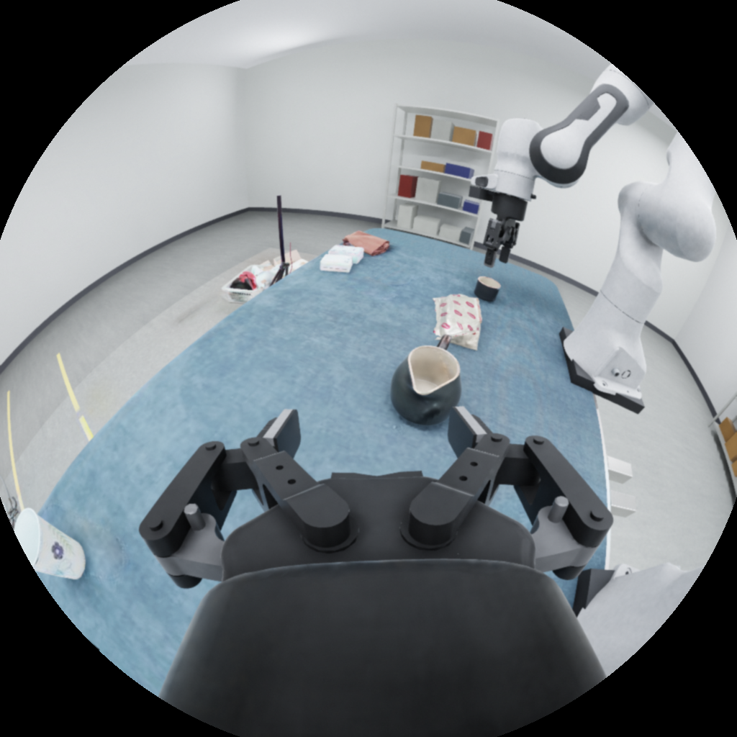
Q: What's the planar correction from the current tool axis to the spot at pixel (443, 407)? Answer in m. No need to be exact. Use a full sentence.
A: Aligning the claw with the spot at pixel (443, 407) in gripper coordinates takes 0.08 m right and 0.04 m down.
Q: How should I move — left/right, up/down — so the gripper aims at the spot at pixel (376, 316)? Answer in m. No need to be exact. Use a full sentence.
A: You point straight at the spot at pixel (376, 316) after moving 0.01 m right and 0.04 m up.
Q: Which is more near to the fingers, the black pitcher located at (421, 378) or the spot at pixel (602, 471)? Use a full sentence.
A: Given the black pitcher located at (421, 378) and the spot at pixel (602, 471), the closer one to the gripper is the black pitcher located at (421, 378).
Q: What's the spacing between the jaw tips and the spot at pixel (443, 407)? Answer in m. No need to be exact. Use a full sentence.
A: From the fingertips, the distance to the spot at pixel (443, 407) comes to 0.16 m.
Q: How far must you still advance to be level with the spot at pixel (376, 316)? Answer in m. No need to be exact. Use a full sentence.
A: For the fingertips to be even with the spot at pixel (376, 316), the arm must advance 0.35 m.
